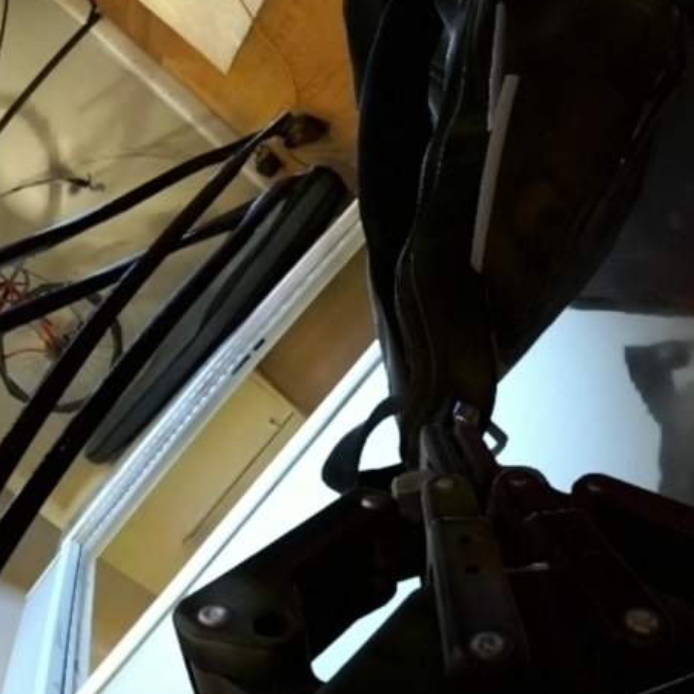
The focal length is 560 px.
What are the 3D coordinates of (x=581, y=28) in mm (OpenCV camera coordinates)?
(67, -93, 135)

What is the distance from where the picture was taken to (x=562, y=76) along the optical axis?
13.3 cm

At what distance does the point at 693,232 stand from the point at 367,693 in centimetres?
50.2

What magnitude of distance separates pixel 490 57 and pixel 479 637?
0.573 ft

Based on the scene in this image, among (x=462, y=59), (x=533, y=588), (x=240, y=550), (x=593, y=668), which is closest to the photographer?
(x=593, y=668)

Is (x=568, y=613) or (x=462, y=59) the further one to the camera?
(x=462, y=59)

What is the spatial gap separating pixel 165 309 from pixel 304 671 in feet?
0.205

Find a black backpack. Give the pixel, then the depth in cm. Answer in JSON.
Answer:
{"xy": [527, 122], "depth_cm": 13.6}

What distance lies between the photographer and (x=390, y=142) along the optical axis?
0.244 m

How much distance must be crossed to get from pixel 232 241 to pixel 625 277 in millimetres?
589

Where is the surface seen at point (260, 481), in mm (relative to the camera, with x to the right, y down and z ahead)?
(-165, 255, 1034)

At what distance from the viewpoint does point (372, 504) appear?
119 mm

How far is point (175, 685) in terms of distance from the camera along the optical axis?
715mm

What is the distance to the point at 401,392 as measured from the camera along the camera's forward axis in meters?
0.215

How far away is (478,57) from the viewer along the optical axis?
0.579 feet

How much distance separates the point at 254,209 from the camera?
0.079 metres

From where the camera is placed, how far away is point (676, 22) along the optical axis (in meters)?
0.168

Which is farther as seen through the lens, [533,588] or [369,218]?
[369,218]
